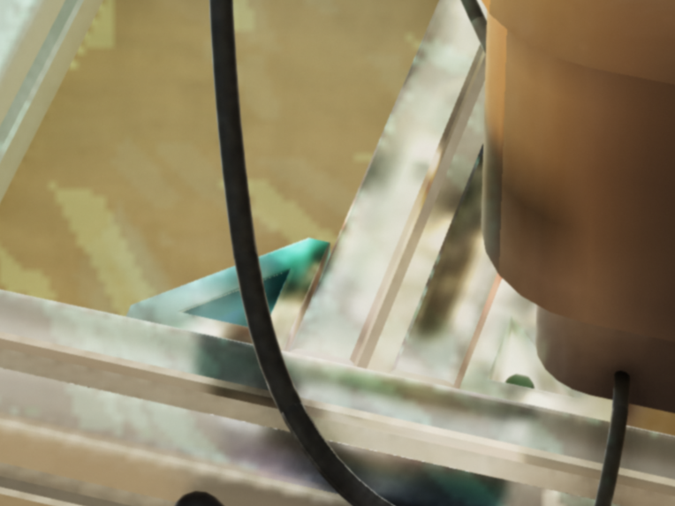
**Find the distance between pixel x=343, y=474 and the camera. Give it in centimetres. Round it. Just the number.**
90

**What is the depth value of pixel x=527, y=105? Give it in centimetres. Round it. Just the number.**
86

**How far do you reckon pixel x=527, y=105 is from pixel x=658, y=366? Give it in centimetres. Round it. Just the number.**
8

